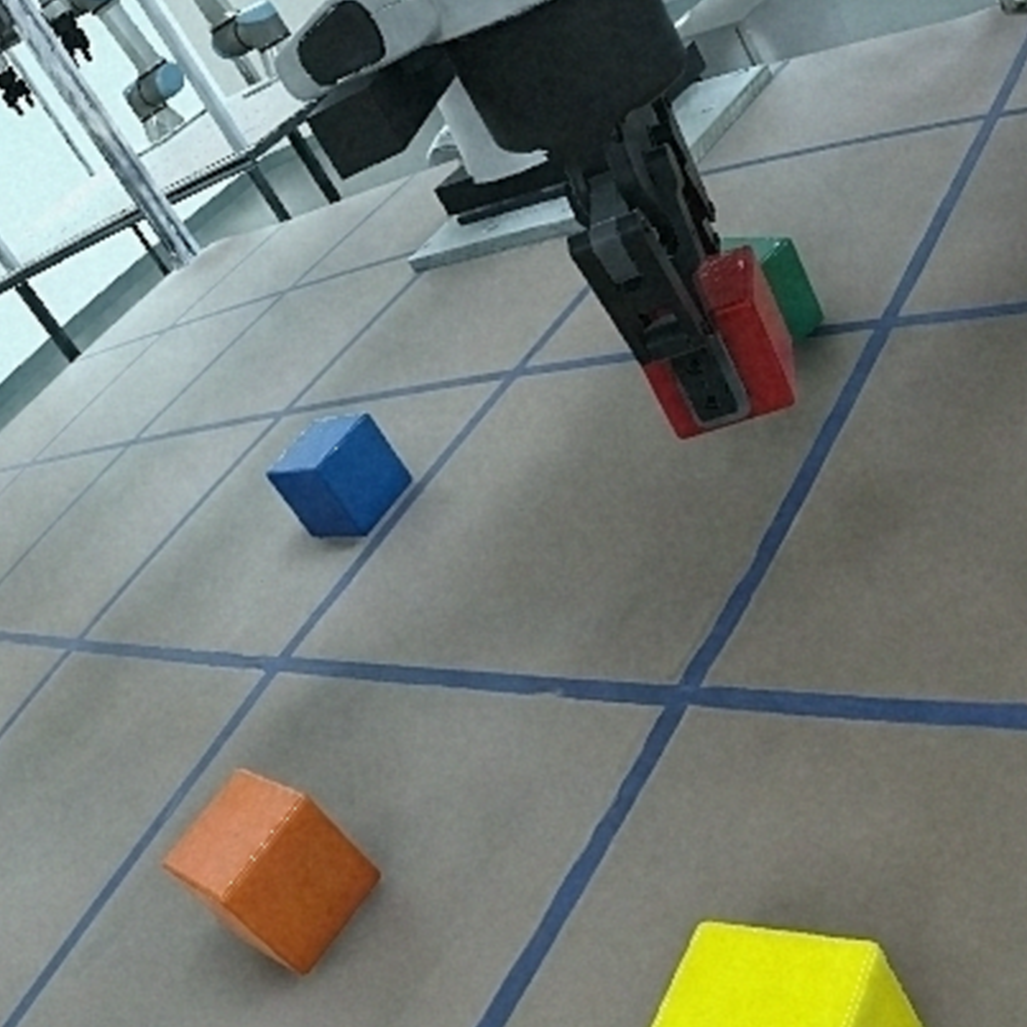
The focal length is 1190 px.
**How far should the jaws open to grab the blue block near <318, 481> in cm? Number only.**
6.8

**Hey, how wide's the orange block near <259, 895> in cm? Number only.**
6.7

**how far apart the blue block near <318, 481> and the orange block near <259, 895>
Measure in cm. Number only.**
28.4

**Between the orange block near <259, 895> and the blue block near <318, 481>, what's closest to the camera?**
orange block

